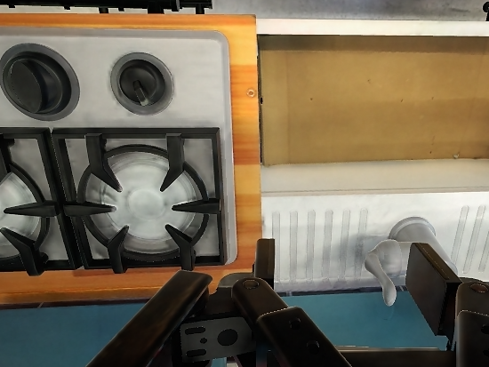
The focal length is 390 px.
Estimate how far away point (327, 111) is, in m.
0.447
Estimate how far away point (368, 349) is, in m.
0.099
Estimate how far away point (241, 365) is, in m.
0.119
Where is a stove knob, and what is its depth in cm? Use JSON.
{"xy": [30, 74], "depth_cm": 29.0}
